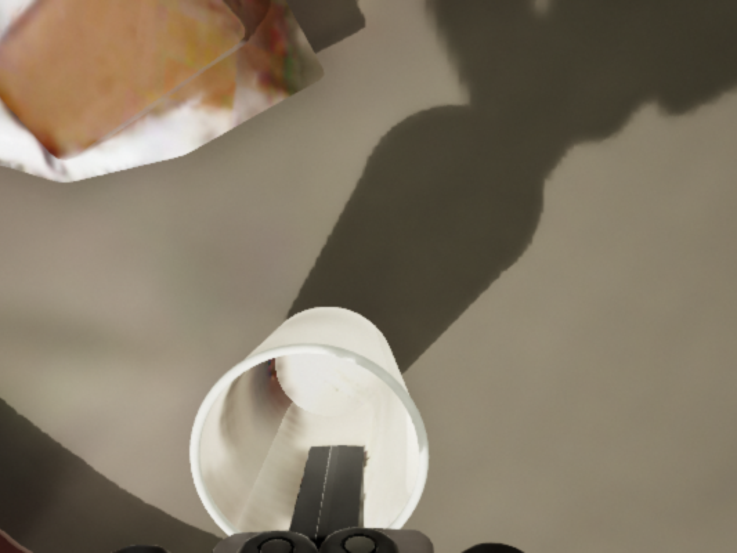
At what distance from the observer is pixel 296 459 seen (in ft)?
0.683

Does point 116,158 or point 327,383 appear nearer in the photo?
point 116,158

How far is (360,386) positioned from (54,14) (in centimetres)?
13.0

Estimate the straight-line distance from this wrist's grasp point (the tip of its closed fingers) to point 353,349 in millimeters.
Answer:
30

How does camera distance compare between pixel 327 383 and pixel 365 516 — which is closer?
pixel 365 516

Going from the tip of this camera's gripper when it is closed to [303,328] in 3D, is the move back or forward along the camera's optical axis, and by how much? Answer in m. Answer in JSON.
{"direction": "forward", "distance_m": 0.024}

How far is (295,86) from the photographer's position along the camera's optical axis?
0.637 ft

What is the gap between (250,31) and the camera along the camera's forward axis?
18.9cm

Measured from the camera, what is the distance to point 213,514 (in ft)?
0.549

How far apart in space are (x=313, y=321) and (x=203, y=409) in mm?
41

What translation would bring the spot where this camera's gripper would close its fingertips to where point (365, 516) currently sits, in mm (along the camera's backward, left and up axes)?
(-22, -6, -12)

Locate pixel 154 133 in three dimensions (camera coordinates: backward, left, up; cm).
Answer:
(-19.5, 5.5, 3.7)

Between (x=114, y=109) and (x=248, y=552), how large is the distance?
12.0 cm

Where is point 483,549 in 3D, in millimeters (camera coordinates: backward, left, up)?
(-110, -17, -40)

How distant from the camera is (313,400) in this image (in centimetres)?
23.2

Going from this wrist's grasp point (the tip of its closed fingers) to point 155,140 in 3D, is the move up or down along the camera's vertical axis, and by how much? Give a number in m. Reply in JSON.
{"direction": "up", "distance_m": 0.080}

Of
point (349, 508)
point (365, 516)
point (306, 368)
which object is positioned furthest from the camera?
point (306, 368)

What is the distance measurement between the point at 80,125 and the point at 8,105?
18 millimetres

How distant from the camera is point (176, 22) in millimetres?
182

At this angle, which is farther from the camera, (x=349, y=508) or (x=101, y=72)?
(x=101, y=72)

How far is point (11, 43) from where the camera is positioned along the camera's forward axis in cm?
18.4

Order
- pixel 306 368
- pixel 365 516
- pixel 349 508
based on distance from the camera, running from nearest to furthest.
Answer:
pixel 349 508
pixel 365 516
pixel 306 368

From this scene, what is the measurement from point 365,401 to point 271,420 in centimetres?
3.0

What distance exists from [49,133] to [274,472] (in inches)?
4.03

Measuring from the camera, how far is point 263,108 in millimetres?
195

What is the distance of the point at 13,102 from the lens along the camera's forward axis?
18.7cm

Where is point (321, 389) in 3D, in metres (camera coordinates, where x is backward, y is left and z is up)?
(-0.231, 0.014, -0.034)
